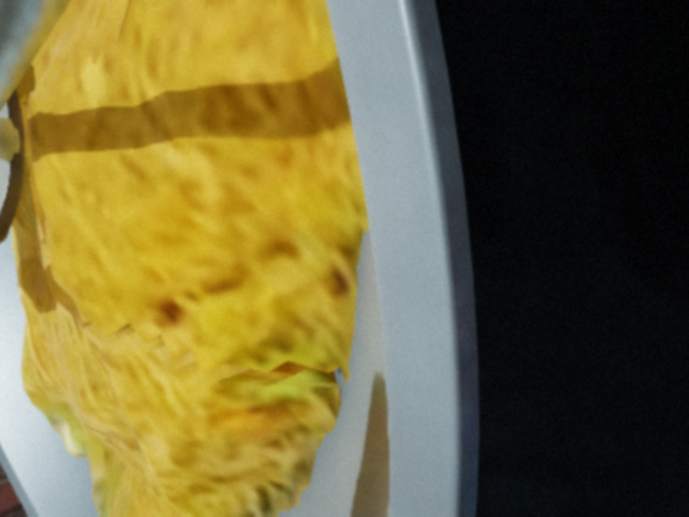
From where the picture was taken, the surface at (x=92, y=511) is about 297 millimetres away.
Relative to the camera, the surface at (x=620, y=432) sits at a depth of 163 millimetres.
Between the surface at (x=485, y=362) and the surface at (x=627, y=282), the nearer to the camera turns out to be the surface at (x=627, y=282).
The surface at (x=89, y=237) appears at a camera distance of 174 millimetres.
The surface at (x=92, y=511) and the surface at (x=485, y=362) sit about 207 millimetres from each other.
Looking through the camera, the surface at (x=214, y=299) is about 171 millimetres away.
